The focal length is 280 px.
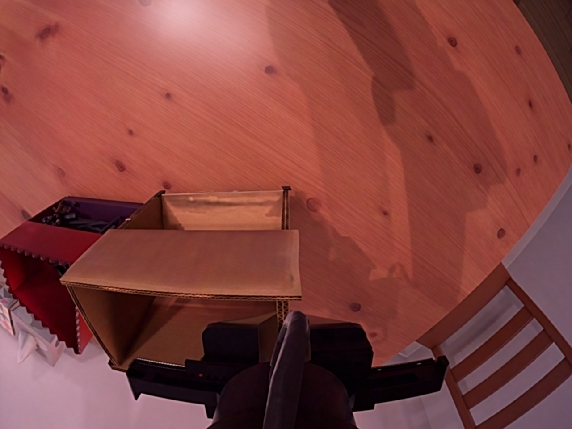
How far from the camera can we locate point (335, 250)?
367 mm

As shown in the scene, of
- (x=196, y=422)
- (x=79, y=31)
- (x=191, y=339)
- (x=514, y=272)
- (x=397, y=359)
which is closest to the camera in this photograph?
(x=191, y=339)

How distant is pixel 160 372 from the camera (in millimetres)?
116

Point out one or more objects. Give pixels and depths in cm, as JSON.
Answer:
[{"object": "chair", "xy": [510, 411], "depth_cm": 46.4}]

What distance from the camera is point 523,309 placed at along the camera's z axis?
2.084 feet

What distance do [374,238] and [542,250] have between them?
139.6cm

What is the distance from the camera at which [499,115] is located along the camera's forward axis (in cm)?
28.3

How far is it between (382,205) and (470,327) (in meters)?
1.36

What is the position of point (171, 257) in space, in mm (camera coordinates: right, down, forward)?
(-74, 28, 166)

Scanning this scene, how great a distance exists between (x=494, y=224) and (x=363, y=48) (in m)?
0.33

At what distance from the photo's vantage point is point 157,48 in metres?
0.26

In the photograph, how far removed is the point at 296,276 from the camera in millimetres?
149

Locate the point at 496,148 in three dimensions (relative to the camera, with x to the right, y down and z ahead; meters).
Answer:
(0.297, -0.093, 0.302)

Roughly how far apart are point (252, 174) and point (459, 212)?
0.29m

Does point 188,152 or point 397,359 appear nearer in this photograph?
point 188,152

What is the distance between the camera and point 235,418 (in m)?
0.07

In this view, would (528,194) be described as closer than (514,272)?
Yes

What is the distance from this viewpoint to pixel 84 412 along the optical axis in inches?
13.74
